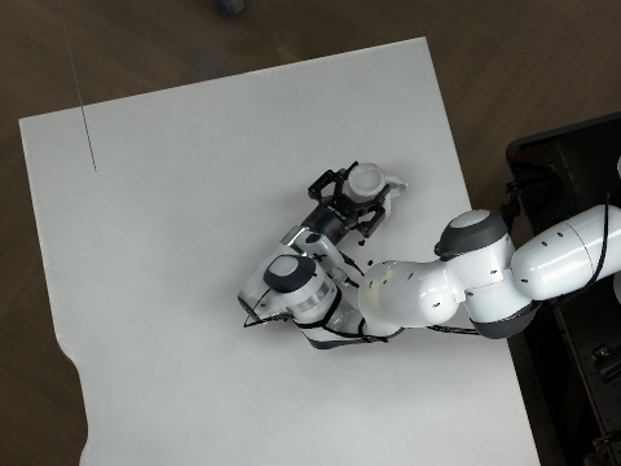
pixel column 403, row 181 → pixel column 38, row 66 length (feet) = 4.4
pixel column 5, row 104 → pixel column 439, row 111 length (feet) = 4.2
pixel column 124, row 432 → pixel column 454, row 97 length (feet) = 4.7
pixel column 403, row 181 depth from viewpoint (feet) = 13.1
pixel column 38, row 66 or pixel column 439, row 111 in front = pixel column 439, row 111
